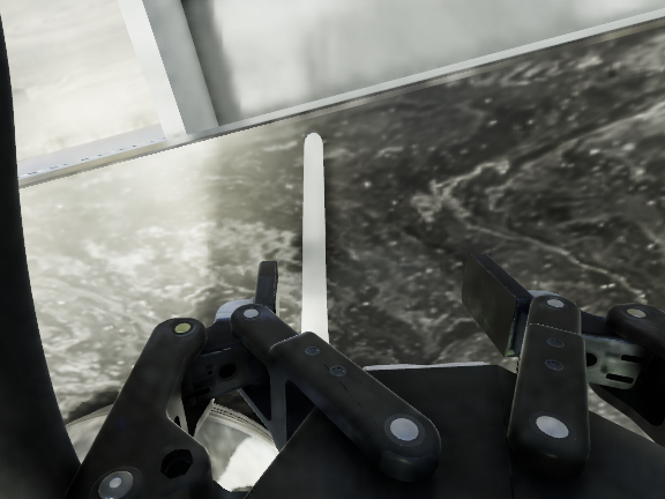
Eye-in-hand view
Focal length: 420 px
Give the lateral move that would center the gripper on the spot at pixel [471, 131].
3.7 cm right

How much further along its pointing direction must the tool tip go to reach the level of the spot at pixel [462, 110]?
0.6 cm

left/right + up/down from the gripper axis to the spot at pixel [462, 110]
3.2 cm right, 6.2 cm up

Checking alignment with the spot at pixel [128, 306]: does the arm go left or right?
Left

